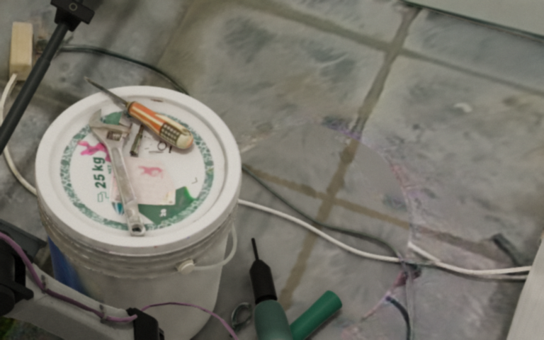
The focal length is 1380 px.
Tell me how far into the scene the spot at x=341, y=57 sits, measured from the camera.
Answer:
approximately 8.8 feet
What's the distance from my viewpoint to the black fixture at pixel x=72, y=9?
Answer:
approximately 7.5 feet
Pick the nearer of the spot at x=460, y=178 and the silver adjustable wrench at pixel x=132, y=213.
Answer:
the silver adjustable wrench at pixel x=132, y=213
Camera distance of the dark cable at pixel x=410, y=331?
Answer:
approximately 7.6 feet
